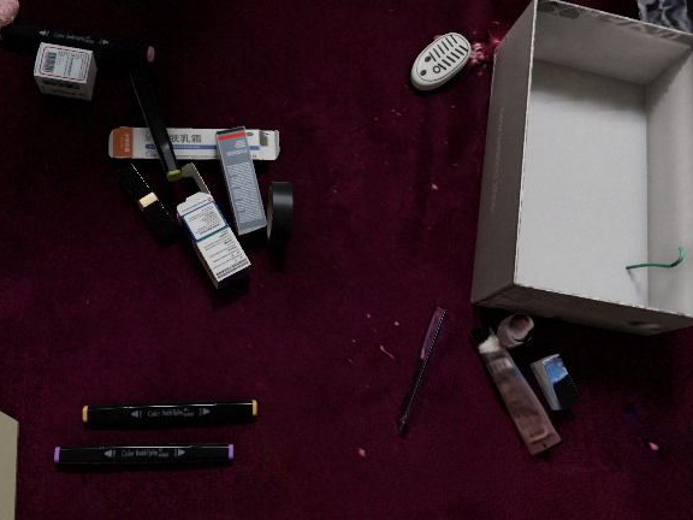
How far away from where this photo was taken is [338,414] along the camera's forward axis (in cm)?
64.1

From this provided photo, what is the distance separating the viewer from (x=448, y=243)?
2.316ft

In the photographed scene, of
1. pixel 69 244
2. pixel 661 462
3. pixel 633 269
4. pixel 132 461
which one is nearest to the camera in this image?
pixel 132 461

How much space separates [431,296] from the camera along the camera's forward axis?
68.7cm

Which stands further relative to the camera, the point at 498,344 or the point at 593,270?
the point at 593,270

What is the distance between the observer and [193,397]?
2.029 ft

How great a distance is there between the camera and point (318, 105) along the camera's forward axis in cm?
71.9

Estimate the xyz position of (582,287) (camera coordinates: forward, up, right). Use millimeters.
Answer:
(720, -28, 240)

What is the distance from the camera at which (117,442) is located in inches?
23.49

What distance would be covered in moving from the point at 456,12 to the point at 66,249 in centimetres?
48.1

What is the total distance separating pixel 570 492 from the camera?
665 millimetres

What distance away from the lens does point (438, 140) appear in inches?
28.89

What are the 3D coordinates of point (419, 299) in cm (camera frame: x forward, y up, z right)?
(68.6, -3.8, 7.1)

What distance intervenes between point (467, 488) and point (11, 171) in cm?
50.9

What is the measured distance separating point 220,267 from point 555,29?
42.0 centimetres

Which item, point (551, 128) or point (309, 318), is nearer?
point (309, 318)

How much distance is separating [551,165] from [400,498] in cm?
37.5

